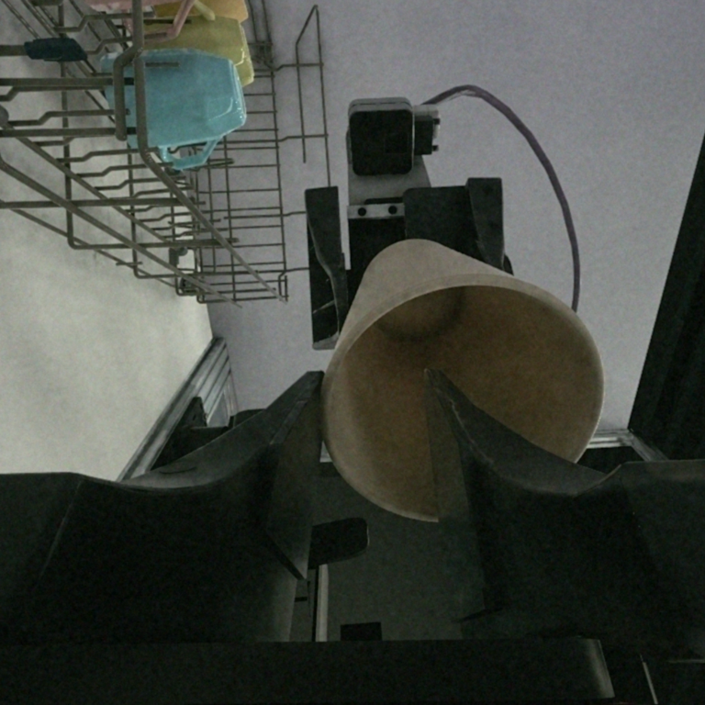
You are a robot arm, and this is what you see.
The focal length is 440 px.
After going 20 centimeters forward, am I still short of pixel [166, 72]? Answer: yep
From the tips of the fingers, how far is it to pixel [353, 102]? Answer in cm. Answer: 21.6
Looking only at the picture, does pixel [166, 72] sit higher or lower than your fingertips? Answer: higher
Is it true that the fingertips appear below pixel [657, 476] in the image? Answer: nope
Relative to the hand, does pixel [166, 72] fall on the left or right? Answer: left
